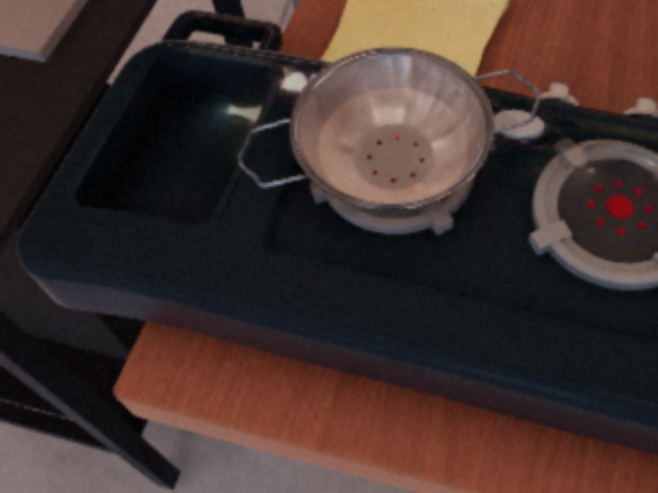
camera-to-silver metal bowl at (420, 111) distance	15.6 inches
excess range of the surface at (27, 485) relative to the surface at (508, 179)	29.4 inches
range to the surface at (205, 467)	43.6 inches
